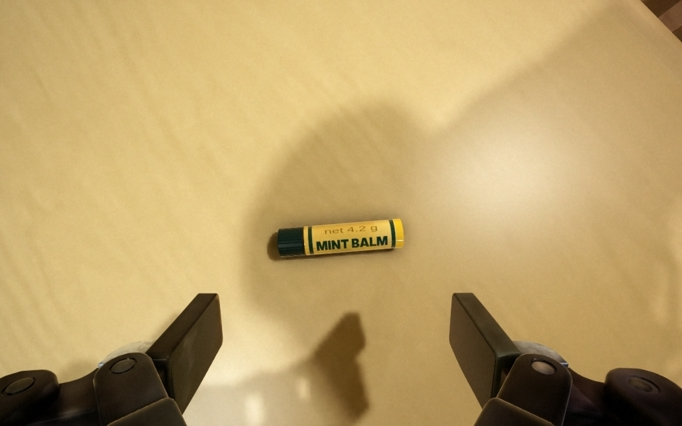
Query: How far from the tips of my gripper is the yellow lip balm at (x=321, y=237)? Give it in centimeters.
Result: Distance from the fingertips to the yellow lip balm at (x=321, y=237): 5 centimetres.
Query: How far is it, along the gripper's heading, from the fingertips to point (x=80, y=116)? Give it in centimeters.
Result: Point (x=80, y=116) lies ahead of the gripper tips, along the gripper axis, by 9 centimetres.
Query: With depth held fixed, what translation aligns the gripper with point (x=80, y=116)? Give it in centimeters.
Result: To point right at point (x=80, y=116), I need to shift 16 centimetres to the left and 8 centimetres up.
Query: Check whether point (x=314, y=47) sits less than 30 centimetres away from the jaw tips. Yes or no?
Result: Yes.
Query: to reach point (x=311, y=196) do the jaws go right? Yes or no?
Result: No.
Query: In the gripper's own frame, where vertically is point (x=311, y=196) compared with the gripper's line of pointing? Give it in centimeters.
Result: Aligning the fingers with point (x=311, y=196), as seen in the wrist camera, takes a vertical move of 3 centimetres up.
Query: Along the gripper's pointing direction, would point (x=311, y=196) lie beyond a 4 centimetres advance? Yes or no?
Result: Yes.
